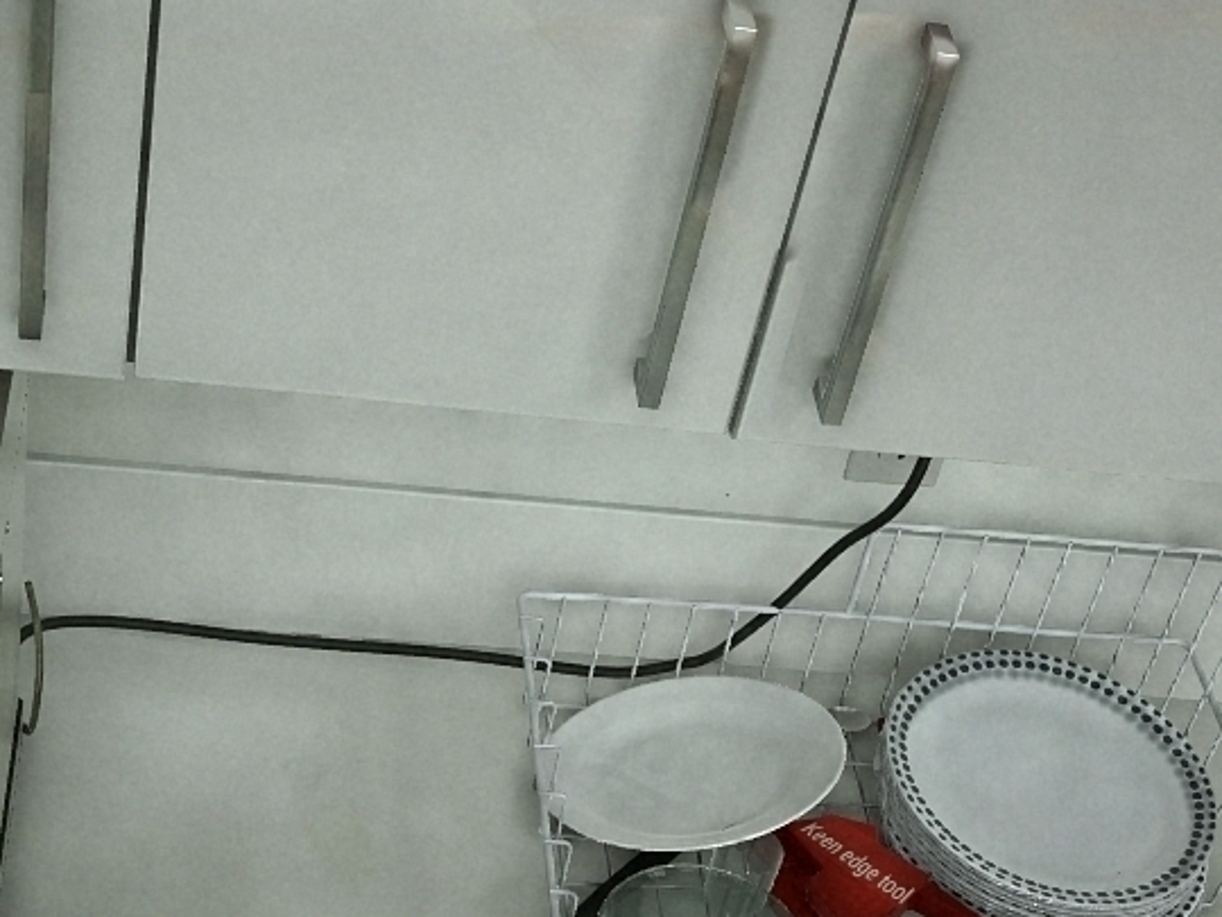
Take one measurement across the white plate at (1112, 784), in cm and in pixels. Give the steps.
Real span ~ 26.3 cm
Edge pixels: (894, 699), (1207, 856)
Apparent span = sqrt((1207 - 894)**2 + (856 - 699)**2) = 350 px
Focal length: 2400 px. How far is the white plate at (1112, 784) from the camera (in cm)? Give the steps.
Distance from the camera = focal length * real span / apparent span = 2400 * 26.3 / 350 = 180.3 cm
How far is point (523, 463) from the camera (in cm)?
180.9
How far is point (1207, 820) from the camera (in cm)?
183.0
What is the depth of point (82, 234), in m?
1.258
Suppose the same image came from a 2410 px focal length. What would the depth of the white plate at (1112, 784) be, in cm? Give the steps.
Distance from the camera = focal length * real span / apparent span = 2410 * 26.3 / 350 = 181.1 cm
